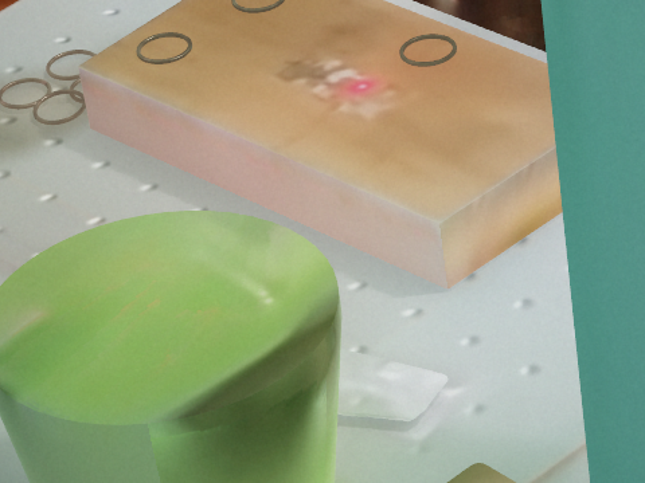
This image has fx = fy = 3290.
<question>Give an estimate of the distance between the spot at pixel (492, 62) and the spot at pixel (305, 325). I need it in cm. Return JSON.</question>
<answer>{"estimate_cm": 22.4}</answer>
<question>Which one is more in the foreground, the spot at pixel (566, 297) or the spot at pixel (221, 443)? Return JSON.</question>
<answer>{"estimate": "spot at pixel (221, 443)"}</answer>
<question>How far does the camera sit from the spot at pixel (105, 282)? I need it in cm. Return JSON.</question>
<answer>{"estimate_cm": 95.8}</answer>
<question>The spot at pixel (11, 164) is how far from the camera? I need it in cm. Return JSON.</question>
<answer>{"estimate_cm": 116.1}</answer>
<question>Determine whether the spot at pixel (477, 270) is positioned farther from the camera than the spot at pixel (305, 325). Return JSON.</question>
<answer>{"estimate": true}</answer>
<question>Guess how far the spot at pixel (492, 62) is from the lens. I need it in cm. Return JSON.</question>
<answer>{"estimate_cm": 112.6}</answer>
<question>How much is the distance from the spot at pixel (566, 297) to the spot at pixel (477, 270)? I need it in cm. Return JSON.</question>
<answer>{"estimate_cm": 3.4}</answer>
